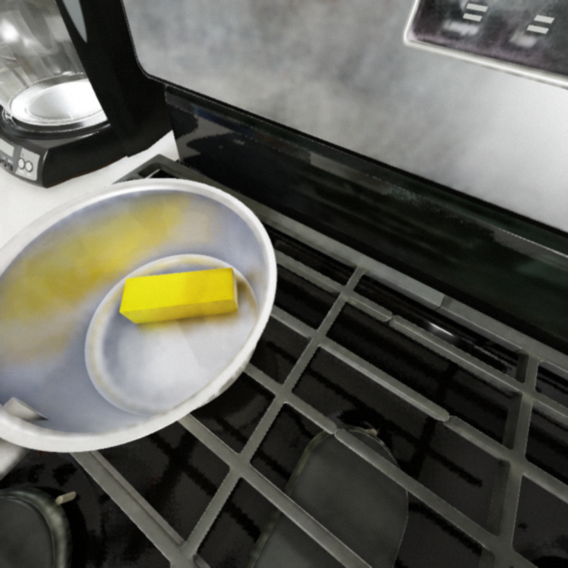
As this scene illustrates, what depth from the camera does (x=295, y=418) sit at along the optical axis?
0.229 meters

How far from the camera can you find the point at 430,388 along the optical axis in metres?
0.243

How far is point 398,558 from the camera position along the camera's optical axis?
185 millimetres

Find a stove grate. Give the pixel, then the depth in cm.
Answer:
[518, 418], 17.5 cm

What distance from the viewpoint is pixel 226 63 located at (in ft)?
0.655

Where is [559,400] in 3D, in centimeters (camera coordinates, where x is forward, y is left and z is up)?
(22.5, -24.8, -10.5)

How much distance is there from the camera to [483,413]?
23.3 cm

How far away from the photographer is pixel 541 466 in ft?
0.703

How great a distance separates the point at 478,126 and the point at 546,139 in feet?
0.108

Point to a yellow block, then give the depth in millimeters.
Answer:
(173, 299), 185 millimeters

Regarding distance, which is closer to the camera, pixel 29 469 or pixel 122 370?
pixel 122 370

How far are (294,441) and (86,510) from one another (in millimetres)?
169

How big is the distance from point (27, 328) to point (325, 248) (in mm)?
225

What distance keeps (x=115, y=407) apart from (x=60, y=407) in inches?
1.51

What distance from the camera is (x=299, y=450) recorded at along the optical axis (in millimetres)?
214

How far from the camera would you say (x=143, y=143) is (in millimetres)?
365

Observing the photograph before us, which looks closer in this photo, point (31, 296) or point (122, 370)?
point (31, 296)

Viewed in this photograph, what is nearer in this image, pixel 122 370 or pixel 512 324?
pixel 122 370

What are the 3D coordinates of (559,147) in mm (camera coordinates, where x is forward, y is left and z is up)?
(132, -146, 72)
